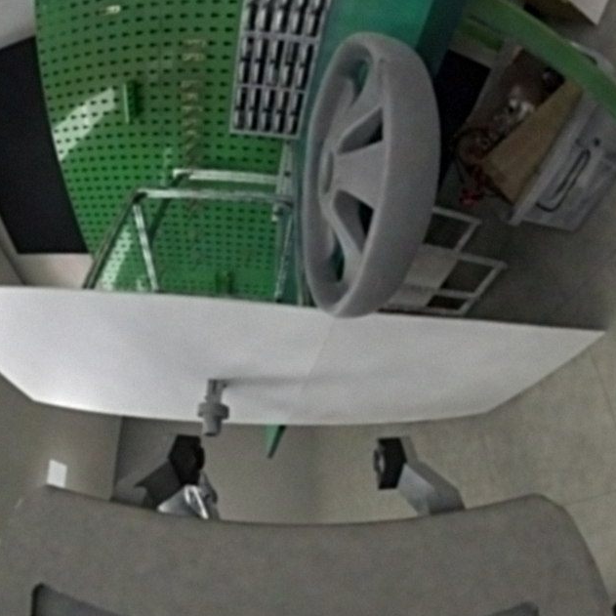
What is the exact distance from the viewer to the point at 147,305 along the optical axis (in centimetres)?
45.4

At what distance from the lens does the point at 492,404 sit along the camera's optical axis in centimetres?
103.7

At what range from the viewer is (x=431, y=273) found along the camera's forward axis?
3.781 ft

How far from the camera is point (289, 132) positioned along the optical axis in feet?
3.038

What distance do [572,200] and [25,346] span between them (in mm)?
1432

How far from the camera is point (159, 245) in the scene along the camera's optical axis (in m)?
1.454

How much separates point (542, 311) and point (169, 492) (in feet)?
3.865

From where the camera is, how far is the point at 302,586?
62 millimetres

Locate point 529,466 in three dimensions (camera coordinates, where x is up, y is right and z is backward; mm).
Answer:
(-535, 773, -844)

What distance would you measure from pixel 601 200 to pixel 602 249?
0.152 metres

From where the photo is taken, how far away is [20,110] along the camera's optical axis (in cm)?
81.6

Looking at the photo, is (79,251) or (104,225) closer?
(104,225)

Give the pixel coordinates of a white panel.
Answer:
(20, 335)

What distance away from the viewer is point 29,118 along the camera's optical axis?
861 millimetres

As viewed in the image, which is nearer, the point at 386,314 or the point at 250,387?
the point at 386,314

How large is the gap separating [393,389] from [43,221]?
1845mm

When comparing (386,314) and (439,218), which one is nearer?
(386,314)

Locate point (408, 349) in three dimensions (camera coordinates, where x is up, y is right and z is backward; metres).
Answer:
(-0.080, 0.195, -0.602)

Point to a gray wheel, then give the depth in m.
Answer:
[402,205], 0.186 m
